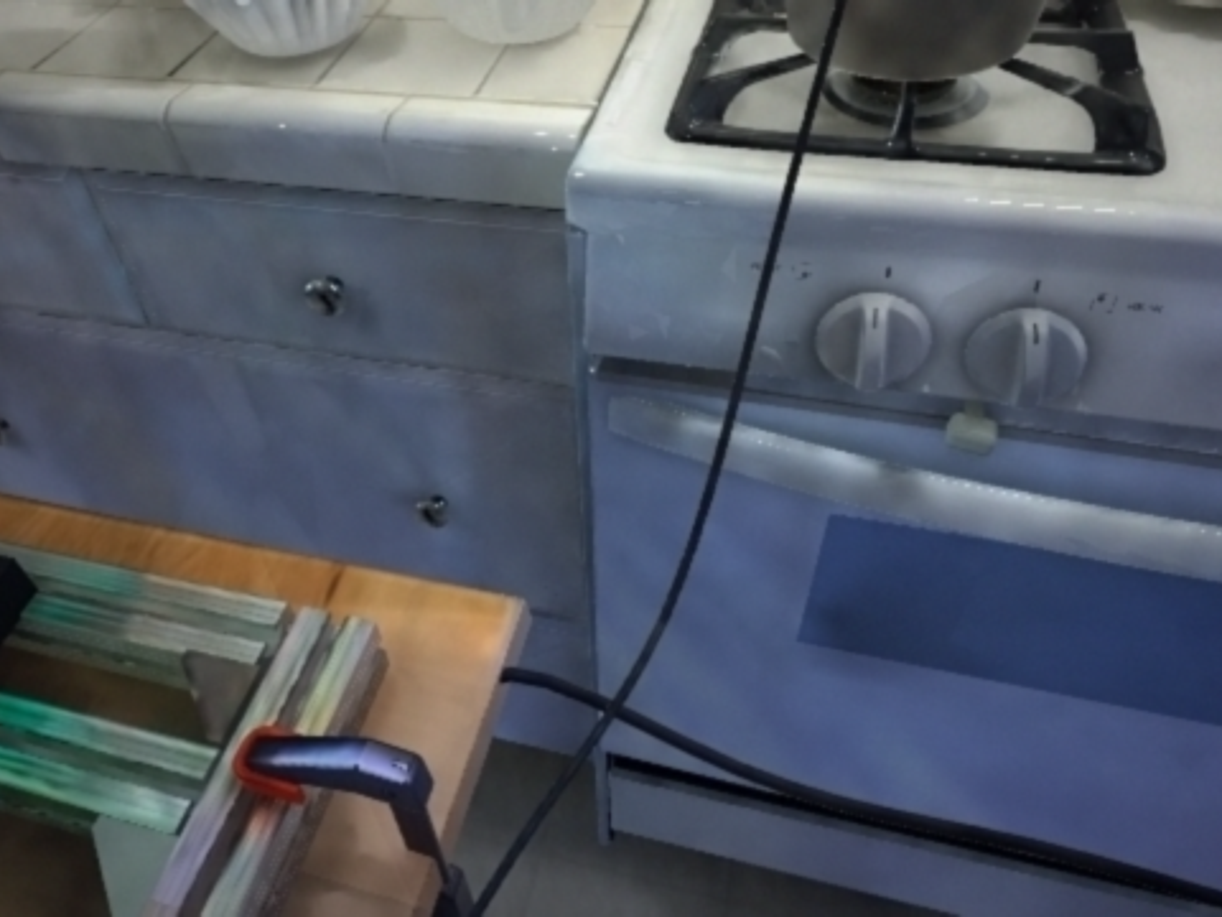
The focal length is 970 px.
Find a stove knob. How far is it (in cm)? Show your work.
Location: (1004, 357)
Edge pixels: (988, 318), (1061, 392)
Span in pixels = sqrt((1061 - 988)**2 + (392 - 318)**2) = 104 px
Physical span ~ 5.5 cm
Depth = focal length * physical span / span in pixels = 970 * 5.5 / 104 = 51.3 cm
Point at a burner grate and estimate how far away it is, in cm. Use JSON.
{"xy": [1113, 59], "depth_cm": 56.5}
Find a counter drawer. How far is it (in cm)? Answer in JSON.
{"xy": [482, 263], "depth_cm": 65.5}
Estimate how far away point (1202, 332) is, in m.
0.486
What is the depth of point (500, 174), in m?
0.593
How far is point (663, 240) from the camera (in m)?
0.543
